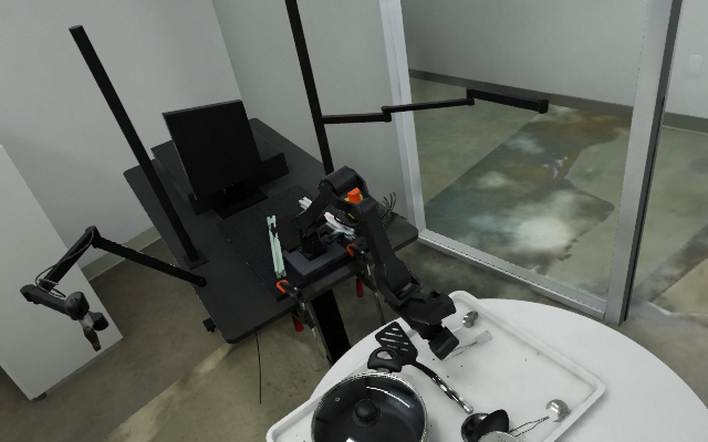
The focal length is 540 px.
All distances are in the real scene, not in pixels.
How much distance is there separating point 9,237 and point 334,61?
1584 mm

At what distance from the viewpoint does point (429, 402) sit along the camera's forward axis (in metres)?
1.26

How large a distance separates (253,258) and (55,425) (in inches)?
57.15

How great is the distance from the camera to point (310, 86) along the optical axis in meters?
1.56

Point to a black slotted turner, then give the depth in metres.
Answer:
(453,395), 1.243 metres

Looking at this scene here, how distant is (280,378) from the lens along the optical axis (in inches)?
90.43

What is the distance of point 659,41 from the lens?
5.065 feet

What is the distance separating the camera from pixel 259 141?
1.99 m

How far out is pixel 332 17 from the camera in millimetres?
2454

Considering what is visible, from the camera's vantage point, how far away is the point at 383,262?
46.50 inches

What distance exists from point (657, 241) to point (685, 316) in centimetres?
48.4

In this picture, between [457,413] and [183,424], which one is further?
[183,424]

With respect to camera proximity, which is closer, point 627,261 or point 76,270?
point 627,261

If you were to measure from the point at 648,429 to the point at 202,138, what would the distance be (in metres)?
1.37

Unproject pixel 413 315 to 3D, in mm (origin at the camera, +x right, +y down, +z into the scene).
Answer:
(129, 206, 1179)

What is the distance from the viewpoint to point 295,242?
1534mm

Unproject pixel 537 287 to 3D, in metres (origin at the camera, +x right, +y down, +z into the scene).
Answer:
(0.819, 0.299, 2.418)

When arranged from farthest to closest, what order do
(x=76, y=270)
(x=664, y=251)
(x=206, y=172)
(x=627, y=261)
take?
(x=664, y=251) > (x=76, y=270) > (x=627, y=261) > (x=206, y=172)
